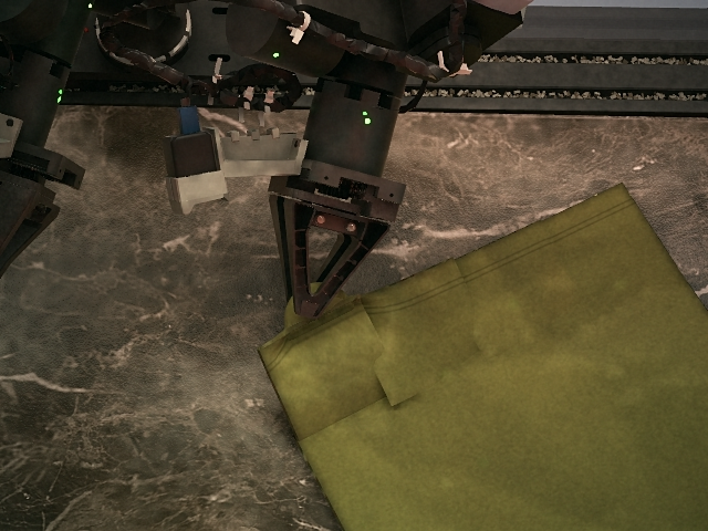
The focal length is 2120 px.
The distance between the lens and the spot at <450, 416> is 1.4 metres.
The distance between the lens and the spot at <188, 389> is 1.4 metres.
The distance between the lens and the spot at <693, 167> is 1.5 metres.
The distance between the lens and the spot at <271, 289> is 1.5 metres.
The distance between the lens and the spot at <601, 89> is 1.5 metres.
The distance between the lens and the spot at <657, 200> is 1.5 metres.
